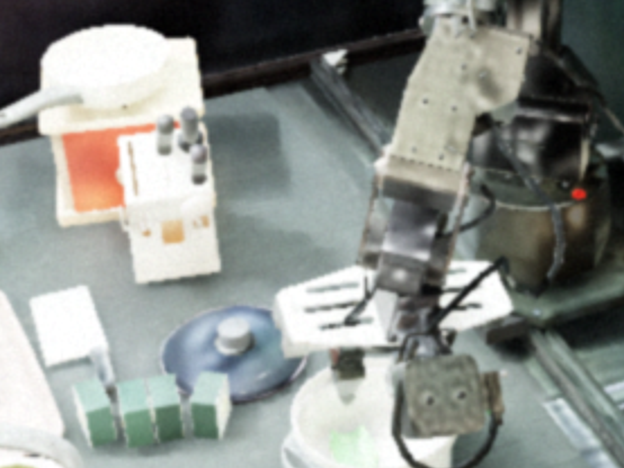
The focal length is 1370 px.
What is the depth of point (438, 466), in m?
0.948
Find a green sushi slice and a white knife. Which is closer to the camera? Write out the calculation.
Green sushi slice: pixel (97, 415), depth ≈ 102.7 cm
White knife: pixel (61, 316), depth ≈ 117.5 cm
Compare the depths: 102.7 < 117.5
Closer to the camera: green sushi slice
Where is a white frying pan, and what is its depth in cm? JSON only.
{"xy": [79, 82], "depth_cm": 129.8}
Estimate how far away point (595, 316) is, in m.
1.135
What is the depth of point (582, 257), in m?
1.115
